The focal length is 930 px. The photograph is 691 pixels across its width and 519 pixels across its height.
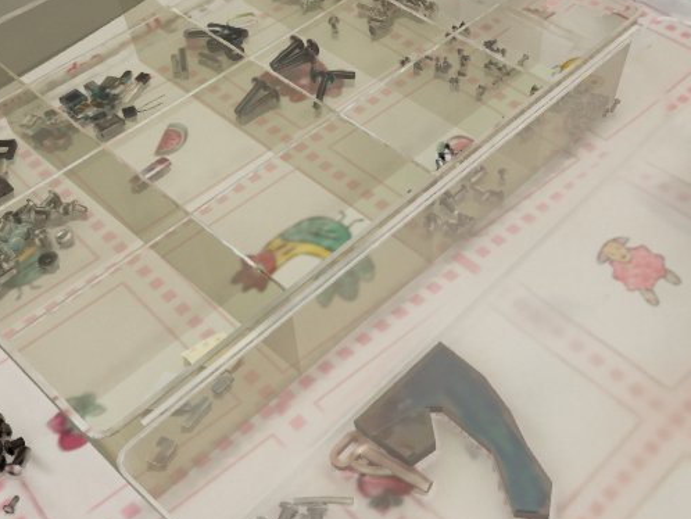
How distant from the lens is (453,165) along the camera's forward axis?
0.890 feet

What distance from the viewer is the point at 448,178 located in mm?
268

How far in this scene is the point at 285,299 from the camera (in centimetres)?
24.6

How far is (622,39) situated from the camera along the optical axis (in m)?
0.302

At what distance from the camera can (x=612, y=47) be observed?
0.300 metres

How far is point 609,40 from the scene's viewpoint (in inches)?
11.89

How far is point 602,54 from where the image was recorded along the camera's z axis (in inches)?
11.73

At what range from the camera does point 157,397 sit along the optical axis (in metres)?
0.230
